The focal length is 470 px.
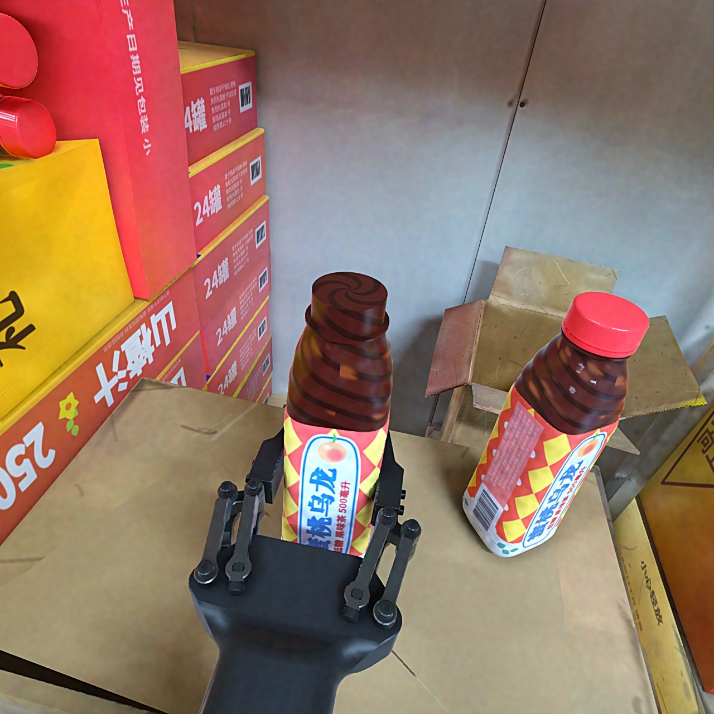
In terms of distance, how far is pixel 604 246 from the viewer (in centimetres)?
72.1

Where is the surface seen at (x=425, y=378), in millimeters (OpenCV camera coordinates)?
(138, 43, 951)

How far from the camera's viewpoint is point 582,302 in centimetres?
25.3

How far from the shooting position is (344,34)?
2.064ft

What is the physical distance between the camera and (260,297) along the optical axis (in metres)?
0.847

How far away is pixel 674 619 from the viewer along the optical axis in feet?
2.367

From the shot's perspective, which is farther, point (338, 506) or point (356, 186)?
point (356, 186)

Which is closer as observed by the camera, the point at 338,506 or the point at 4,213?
the point at 338,506

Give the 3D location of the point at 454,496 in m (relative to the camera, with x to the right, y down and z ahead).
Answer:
(0.083, 0.119, 0.399)

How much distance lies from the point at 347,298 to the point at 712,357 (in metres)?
0.728

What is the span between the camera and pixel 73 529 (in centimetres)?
34.6

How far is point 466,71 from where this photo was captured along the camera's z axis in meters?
0.625

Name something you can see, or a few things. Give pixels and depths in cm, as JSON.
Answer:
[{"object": "tea bottle", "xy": [344, 418], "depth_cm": 22.2}]

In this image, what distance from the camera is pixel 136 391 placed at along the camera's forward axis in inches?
17.96

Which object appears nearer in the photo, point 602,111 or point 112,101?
point 112,101

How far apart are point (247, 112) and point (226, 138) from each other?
3.05 inches

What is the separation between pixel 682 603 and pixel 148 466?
2.629ft

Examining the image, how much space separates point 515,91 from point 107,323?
22.85 inches
